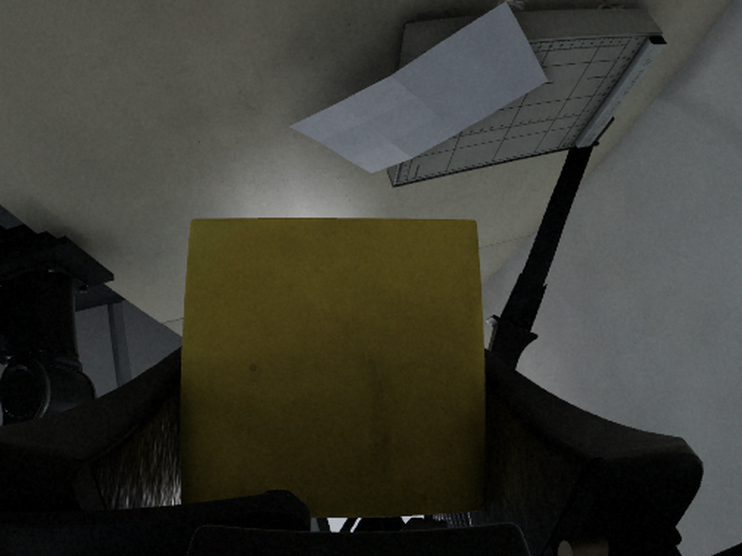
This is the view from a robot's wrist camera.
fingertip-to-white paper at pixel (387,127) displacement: 4.2 cm to the right, 4.5 cm up, 25.2 cm forward
